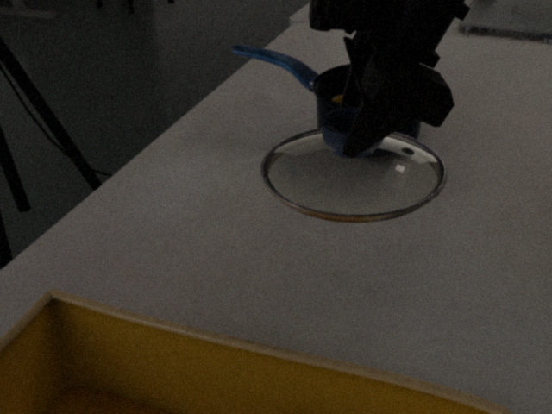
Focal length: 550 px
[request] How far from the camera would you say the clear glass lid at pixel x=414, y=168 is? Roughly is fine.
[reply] About 49 cm
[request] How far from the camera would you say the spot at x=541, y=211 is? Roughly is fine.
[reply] About 69 cm
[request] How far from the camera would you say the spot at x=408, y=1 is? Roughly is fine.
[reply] About 41 cm
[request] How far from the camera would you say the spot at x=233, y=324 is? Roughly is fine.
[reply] About 56 cm
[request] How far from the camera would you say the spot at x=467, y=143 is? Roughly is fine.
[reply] About 84 cm
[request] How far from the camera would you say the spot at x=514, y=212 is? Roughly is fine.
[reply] About 69 cm
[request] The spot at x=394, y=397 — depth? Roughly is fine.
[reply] About 41 cm
